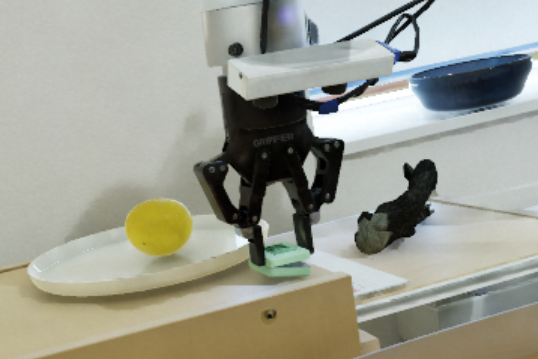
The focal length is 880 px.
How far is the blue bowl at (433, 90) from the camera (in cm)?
127.0
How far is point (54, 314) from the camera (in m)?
0.826
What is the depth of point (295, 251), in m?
0.796
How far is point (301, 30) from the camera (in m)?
0.736
